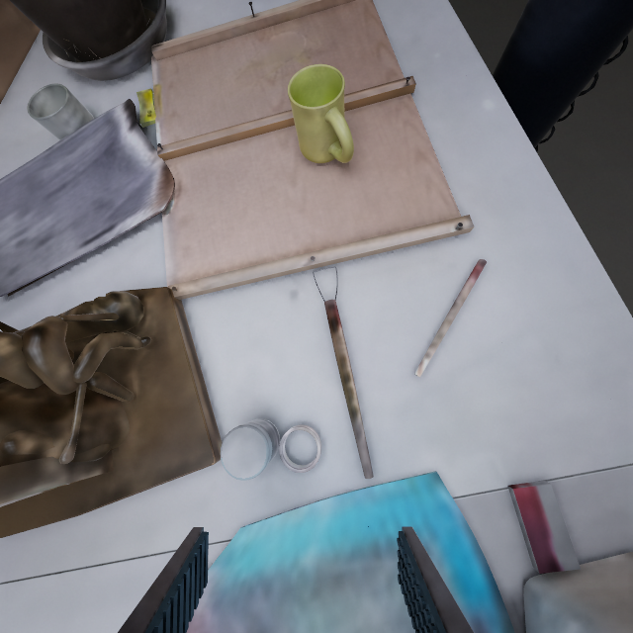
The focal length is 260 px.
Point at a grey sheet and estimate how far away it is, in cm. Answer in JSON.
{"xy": [120, 170], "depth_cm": 46.4}
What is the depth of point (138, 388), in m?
0.35
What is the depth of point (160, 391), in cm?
34.6
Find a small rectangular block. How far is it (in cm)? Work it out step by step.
Position in the image: (552, 535)
Opposite edges: (523, 534), (563, 520)
Apparent span = sqrt((563 - 523)^2 + (534 - 520)^2) = 42 px
Physical span ≈ 4.5 cm
Depth = focal length * physical span / apparent span = 260 * 4.5 / 42 = 27.9 cm
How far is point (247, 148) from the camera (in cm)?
45.6
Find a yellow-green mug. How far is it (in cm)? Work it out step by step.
Position in the image: (323, 94)
Opposite edges: (293, 118), (344, 111)
Apparent span = sqrt((344 - 293)^2 + (118 - 111)^2) = 51 px
Physical span ≈ 7.2 cm
Depth = focal length * physical span / apparent span = 260 * 7.2 / 51 = 36.7 cm
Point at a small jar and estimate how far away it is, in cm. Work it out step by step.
Position in the image: (247, 456)
Opposite edges: (231, 429), (267, 465)
Apparent span = sqrt((267 - 231)^2 + (465 - 429)^2) = 51 px
Physical span ≈ 5.7 cm
Depth = focal length * physical span / apparent span = 260 * 5.7 / 51 = 29.1 cm
